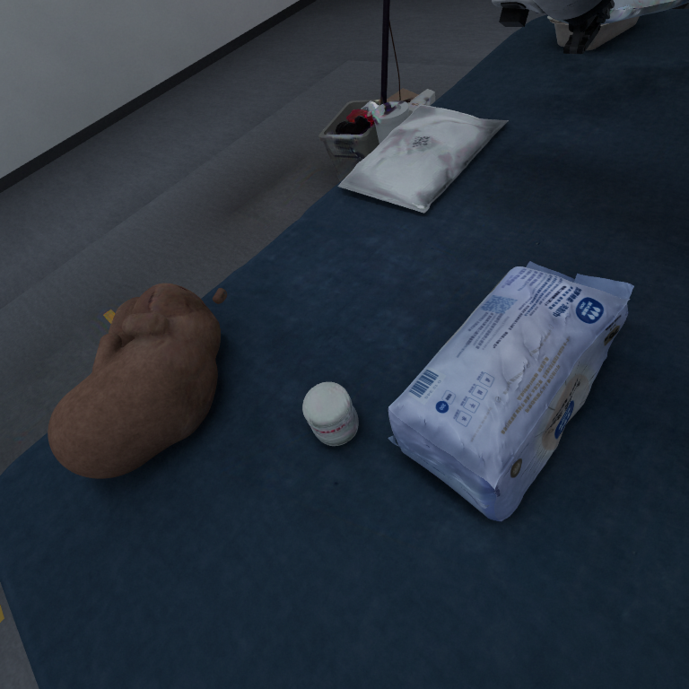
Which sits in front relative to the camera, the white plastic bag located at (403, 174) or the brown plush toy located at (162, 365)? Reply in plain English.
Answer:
The brown plush toy is closer to the camera.
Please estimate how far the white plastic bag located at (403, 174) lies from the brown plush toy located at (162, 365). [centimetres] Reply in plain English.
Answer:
Close to 48 centimeters.
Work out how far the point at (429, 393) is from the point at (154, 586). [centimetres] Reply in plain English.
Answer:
Roughly 33 centimeters in a straight line.
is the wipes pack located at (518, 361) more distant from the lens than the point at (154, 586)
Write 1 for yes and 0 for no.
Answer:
0
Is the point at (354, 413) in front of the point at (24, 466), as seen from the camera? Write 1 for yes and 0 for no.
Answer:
1
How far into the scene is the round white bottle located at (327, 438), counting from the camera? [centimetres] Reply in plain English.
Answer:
About 41 centimeters.
